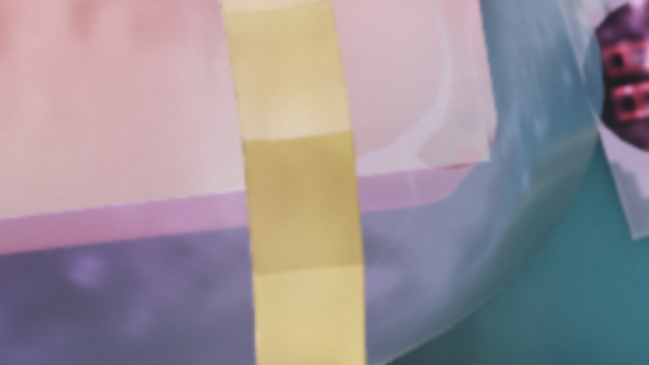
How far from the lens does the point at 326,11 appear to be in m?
0.147

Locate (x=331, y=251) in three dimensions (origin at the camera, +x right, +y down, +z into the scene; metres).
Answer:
(0.001, 0.009, 0.146)

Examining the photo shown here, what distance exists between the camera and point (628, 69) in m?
0.215

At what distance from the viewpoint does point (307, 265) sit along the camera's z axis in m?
0.146

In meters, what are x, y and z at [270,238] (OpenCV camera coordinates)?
(-0.007, 0.008, 0.145)

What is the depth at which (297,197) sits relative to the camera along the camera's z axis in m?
0.145

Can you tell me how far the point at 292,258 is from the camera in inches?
5.72

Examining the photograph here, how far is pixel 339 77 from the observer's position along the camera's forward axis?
146 millimetres

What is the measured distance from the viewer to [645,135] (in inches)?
8.39

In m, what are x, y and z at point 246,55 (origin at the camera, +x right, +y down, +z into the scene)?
(-0.011, -0.017, 0.145)

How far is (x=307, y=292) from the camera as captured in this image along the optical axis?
14.7cm

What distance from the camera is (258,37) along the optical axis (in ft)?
0.476
